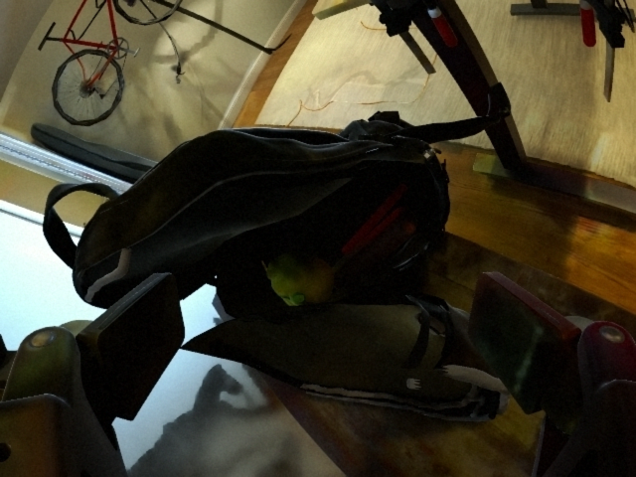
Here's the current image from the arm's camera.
> depth check: the red marker @ <391, 203> beyond the spot at <570, 58>?
1: No 2: Yes
1
> The spot at <378, 95> nearer to the lens than the black backpack @ <230, 213>?
1: No 2: Yes
1
> From the camera, how far is the spot at <317, 264>?
1: 23.5 centimeters 2: 37.1 centimeters
2
> Please report how much more distance separates the camera from the spot at <428, 51> than from the spot at <354, 186>.
1: 92.0 centimeters 2: 49.8 centimeters
1
> Tell me the distance from the viewpoint to the spot at <420, 87>.
1: 138.0 centimeters 2: 81.4 centimeters
1
